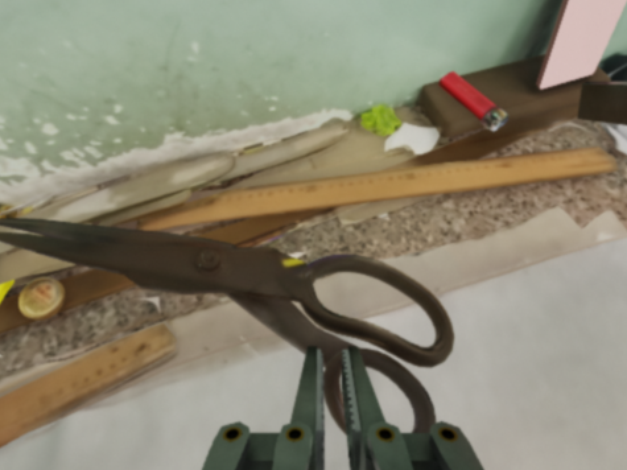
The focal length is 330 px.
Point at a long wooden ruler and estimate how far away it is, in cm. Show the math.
Position in the image: (396, 182)
Edge pixels: (158, 214), (613, 157)
Size in the image = √((613 − 158)² + (214 − 157)²) = 459 px
Actual size ≈ 46.8 cm
Depth = focal length × actual size / size in the image = 330 × 46.8 / 459 = 33.6 cm
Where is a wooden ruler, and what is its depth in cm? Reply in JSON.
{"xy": [0, 420], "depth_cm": 25.5}
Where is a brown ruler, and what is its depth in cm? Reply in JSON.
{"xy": [449, 152], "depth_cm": 36.0}
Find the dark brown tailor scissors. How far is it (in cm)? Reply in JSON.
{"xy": [163, 266], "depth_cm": 19.0}
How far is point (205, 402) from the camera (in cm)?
26.0
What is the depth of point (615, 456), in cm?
24.5
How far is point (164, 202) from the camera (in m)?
0.320
